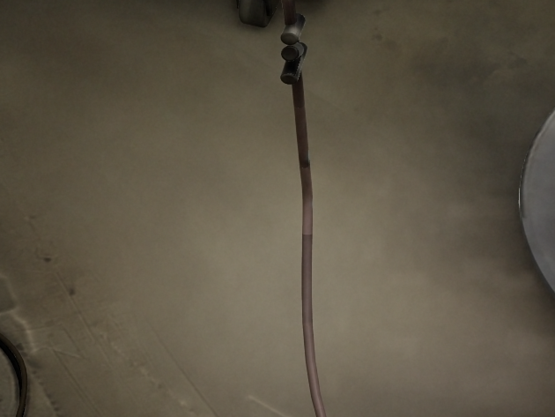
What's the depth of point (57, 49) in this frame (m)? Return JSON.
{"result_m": 1.82}
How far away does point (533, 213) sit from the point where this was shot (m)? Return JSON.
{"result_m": 1.56}
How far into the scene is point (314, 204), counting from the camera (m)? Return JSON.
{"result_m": 1.61}
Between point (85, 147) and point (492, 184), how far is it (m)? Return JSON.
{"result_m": 0.53}
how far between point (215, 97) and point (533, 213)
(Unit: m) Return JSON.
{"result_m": 0.47}
